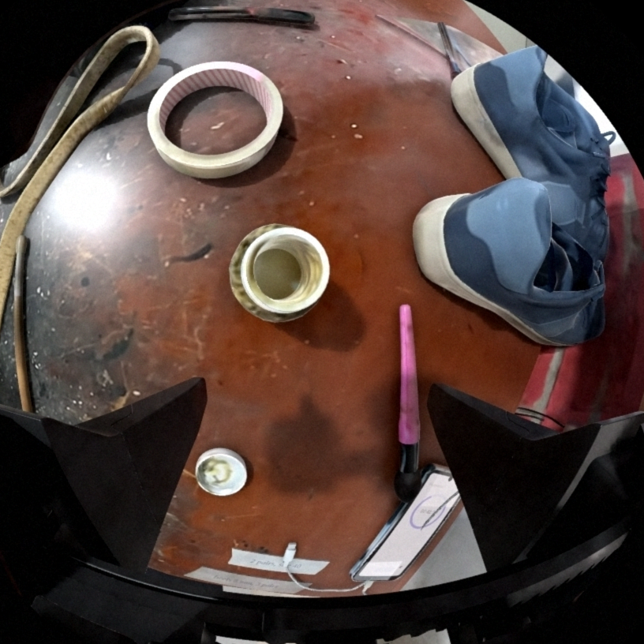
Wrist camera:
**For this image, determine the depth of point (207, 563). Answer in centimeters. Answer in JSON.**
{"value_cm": 21.5}

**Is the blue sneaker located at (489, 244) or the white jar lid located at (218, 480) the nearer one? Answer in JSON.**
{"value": "blue sneaker"}

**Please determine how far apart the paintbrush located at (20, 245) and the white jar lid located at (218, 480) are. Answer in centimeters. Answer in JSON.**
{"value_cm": 24.2}

